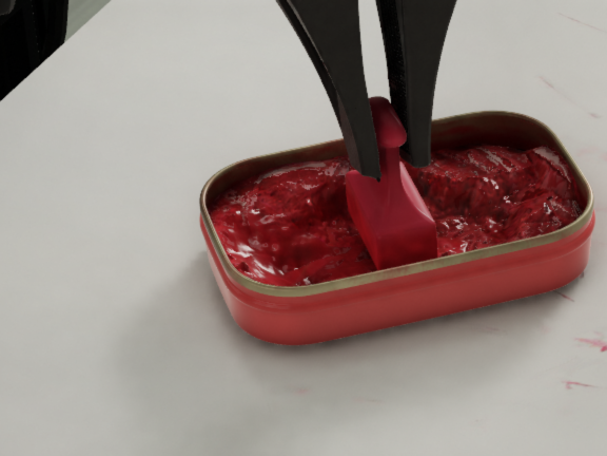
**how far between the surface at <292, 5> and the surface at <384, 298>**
10.3 cm

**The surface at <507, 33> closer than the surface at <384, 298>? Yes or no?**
No

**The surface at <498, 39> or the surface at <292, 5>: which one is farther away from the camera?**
The surface at <498, 39>

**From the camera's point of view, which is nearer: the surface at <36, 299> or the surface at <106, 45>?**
The surface at <36, 299>

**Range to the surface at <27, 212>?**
92.3 cm

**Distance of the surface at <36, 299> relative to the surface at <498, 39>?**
23.1 cm

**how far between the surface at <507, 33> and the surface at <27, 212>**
21.2 cm

